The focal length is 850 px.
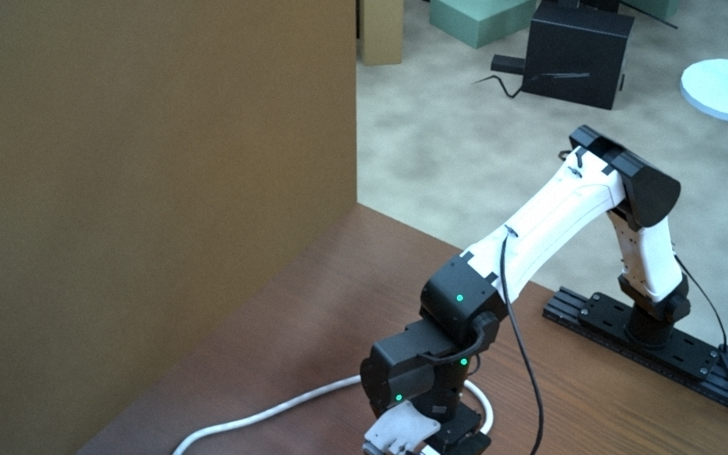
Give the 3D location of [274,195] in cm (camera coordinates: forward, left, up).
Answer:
(130.6, 13.8, 5.0)

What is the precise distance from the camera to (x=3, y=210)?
889 mm

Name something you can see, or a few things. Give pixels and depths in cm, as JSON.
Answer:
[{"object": "white power cord", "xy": [257, 417], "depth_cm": 117.4}]

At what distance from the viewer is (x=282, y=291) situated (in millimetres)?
1374

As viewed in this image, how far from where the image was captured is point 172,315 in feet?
3.962

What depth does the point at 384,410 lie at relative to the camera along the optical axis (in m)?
1.025

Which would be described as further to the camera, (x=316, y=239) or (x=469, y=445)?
(x=316, y=239)

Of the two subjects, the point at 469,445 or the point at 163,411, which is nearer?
the point at 469,445

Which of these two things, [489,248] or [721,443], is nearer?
[489,248]

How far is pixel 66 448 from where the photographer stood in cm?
112.6

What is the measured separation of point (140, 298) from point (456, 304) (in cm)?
46.8

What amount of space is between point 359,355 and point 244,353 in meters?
0.173

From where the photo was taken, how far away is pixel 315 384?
1.234 m

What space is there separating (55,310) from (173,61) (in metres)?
0.326

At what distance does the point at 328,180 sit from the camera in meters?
1.428

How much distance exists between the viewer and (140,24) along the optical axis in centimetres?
94.6

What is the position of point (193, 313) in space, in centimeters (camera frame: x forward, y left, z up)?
(124.8, 25.1, -12.6)

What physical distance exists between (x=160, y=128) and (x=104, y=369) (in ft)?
1.101
